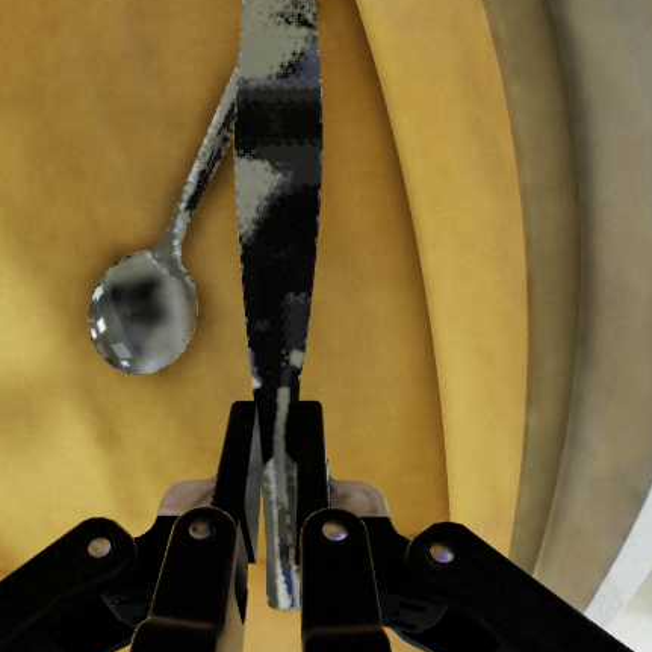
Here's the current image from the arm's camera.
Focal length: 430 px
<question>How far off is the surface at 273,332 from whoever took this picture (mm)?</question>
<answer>About 96 mm</answer>
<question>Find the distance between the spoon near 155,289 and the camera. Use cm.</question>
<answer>About 15.7 cm</answer>
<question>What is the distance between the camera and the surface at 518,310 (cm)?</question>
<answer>About 7.7 cm</answer>
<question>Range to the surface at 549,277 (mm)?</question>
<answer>About 68 mm</answer>
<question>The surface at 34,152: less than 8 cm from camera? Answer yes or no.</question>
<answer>No</answer>
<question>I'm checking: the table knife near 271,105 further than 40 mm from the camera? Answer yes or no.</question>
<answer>Yes</answer>
